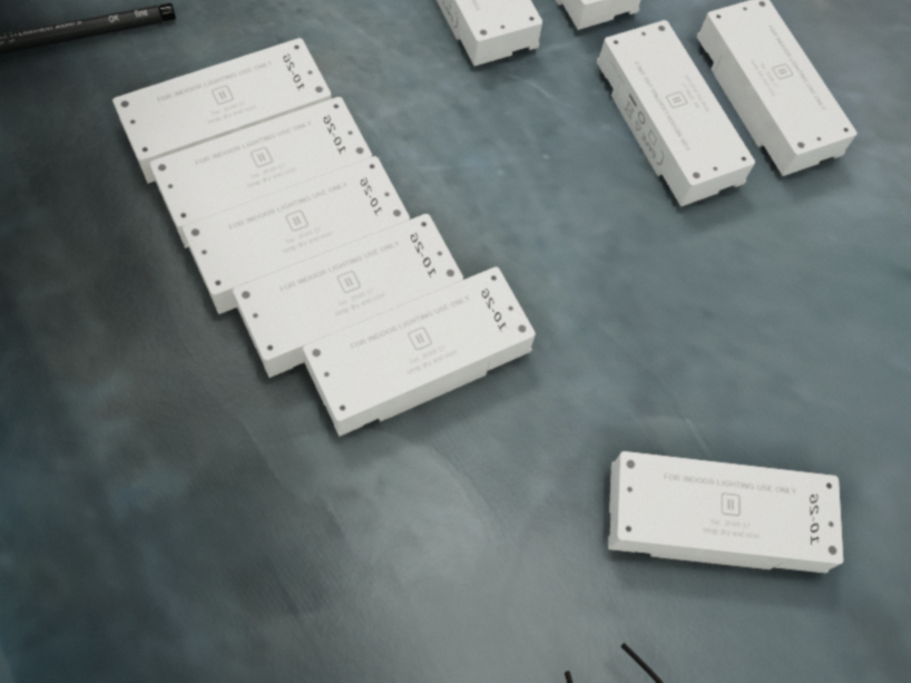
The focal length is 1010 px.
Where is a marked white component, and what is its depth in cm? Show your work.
Position in the image: (203, 94)
Edge pixels: (129, 141), (313, 60)
Span in the image = sqrt((313 - 129)**2 + (141 - 60)**2) = 201 px
True span ~ 9.5 cm
Distance = focal length * true span / span in the image = 1010 * 9.5 / 201 = 47.7 cm
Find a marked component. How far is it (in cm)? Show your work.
Position in the image: (343, 194)
Edge pixels: (199, 271), (393, 185)
Span in the image = sqrt((393 - 199)**2 + (271 - 185)**2) = 212 px
True span ~ 9.5 cm
Distance = focal length * true span / span in the image = 1010 * 9.5 / 212 = 45.3 cm
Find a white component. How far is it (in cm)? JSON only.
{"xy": [479, 22], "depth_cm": 51.1}
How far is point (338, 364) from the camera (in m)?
0.428
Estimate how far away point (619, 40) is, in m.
0.516
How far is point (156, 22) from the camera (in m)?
0.516
